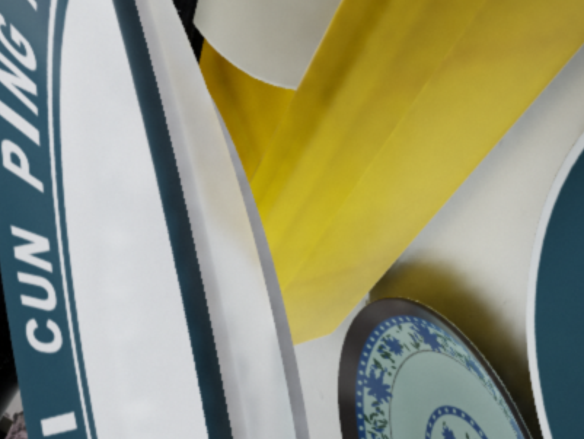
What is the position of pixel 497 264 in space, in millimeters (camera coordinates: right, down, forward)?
(73, 16, 378)

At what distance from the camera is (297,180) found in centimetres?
28.9

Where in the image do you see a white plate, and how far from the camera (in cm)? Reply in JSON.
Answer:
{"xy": [192, 388], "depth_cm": 14.3}

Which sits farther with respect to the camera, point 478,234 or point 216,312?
point 478,234

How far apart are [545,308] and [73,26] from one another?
198mm

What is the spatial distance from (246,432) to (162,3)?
3.7 cm

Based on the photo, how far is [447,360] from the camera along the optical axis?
0.408m

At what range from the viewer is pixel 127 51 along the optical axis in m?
0.078

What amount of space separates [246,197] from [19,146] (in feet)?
0.361

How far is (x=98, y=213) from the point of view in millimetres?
195

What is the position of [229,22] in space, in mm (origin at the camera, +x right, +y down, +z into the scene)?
(-22, -69, 379)

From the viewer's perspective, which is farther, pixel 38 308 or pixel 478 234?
pixel 478 234

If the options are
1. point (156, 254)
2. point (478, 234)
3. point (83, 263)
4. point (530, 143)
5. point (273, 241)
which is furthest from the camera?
point (478, 234)

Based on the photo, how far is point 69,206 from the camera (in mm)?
210

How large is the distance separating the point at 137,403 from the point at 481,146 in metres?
0.196

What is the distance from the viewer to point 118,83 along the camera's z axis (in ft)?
0.524

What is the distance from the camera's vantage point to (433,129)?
32.1cm

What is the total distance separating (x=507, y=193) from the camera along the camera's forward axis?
0.363m
